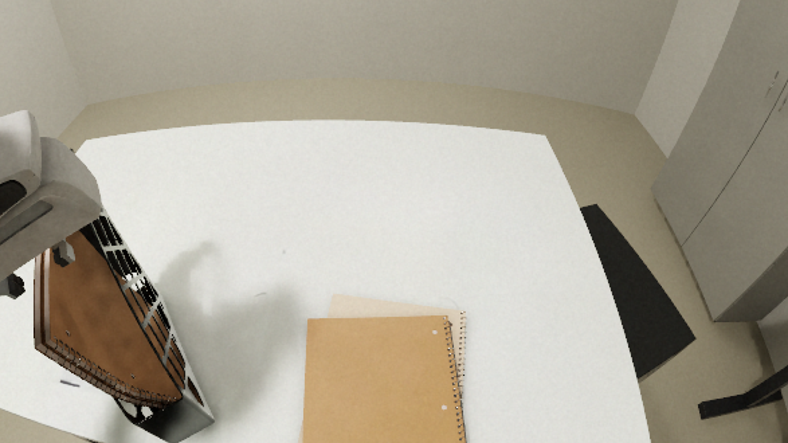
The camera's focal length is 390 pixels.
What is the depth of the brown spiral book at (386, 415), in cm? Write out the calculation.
Physical size ≈ 19.8 cm
Opposite edges: (303, 418), (463, 414)
Apparent size = √((463 - 303)² + (418 - 414)²) = 160 px
Depth = focal length × physical size / apparent size = 390 × 19.8 / 160 = 48.3 cm
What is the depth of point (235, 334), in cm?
54.5
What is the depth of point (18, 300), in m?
0.558
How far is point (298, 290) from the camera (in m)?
0.593
